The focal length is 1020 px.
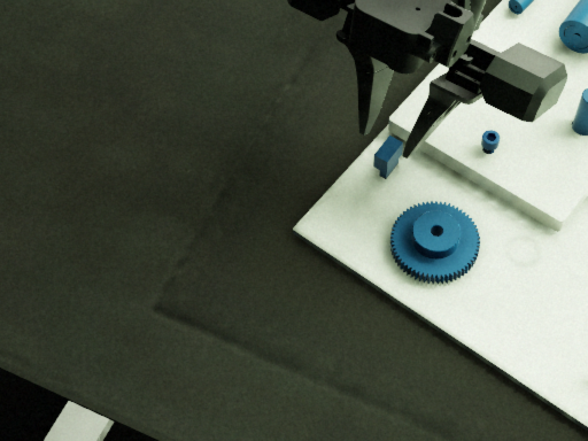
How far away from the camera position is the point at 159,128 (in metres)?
0.79

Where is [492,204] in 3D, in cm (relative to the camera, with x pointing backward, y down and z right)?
(-73.7, -1.1, 14.3)

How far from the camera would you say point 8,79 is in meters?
0.82

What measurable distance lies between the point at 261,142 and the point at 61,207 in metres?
0.16

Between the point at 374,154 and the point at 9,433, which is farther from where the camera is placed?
the point at 9,433

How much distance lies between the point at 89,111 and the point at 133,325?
0.19 metres

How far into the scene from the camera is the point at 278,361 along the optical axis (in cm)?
68.7

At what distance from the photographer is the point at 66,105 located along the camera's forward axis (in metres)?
0.81

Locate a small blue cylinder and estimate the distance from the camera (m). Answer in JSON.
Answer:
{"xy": [489, 141], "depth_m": 0.732}

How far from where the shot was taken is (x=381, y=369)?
0.68 m

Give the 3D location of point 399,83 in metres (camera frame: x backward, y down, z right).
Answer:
(-0.806, -0.108, 0.083)

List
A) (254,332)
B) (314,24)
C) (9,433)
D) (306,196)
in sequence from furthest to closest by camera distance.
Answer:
(9,433) > (314,24) > (306,196) > (254,332)

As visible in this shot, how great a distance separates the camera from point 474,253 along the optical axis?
705 millimetres

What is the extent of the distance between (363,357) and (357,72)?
0.636ft

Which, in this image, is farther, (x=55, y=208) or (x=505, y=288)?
(x=55, y=208)

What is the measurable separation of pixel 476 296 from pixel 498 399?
0.07m

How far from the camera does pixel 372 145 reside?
76.9 centimetres

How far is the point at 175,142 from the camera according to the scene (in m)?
0.79
